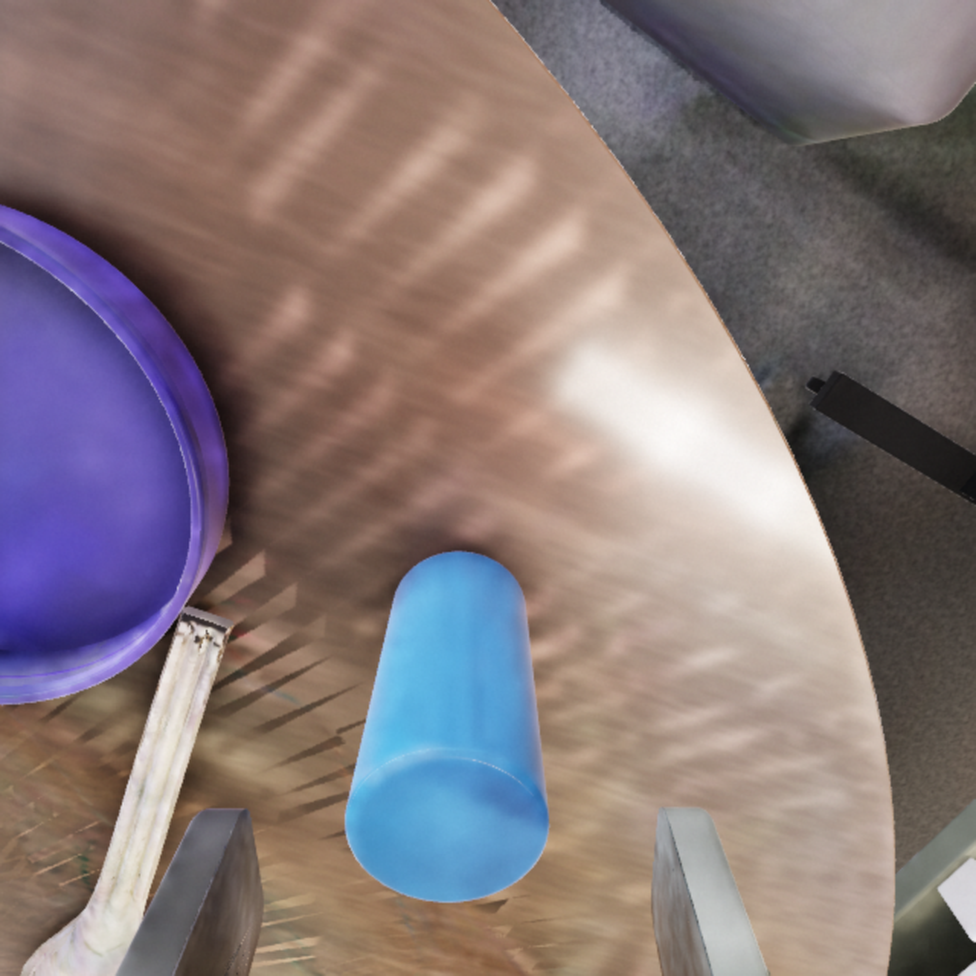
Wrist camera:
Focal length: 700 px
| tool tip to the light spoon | 137mm |
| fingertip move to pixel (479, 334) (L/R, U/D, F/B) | 3mm right, 62mm up and 59mm forward |
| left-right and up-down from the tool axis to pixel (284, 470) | 37mm left and 35mm up |
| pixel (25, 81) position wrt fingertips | 73mm left, 104mm up and 58mm forward |
